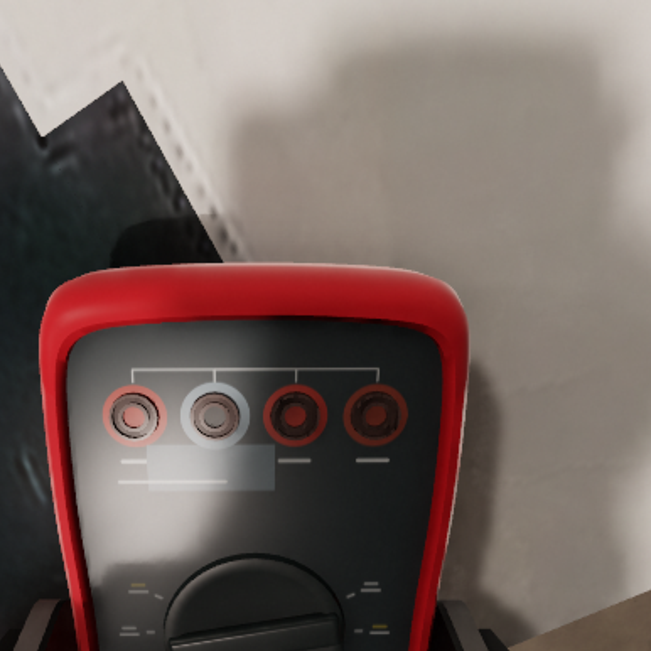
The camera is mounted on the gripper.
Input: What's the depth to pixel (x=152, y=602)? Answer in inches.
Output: It's roughly 3.0 inches from the lens.
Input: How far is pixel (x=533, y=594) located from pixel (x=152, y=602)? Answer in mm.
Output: My estimate is 130 millimetres.
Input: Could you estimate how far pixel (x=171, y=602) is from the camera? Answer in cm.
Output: That's 7.6 centimetres.
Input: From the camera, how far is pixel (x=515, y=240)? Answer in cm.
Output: About 12.6 centimetres.
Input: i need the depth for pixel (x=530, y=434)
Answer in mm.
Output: 135 millimetres from the camera.
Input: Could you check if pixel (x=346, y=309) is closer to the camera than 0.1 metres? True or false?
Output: true
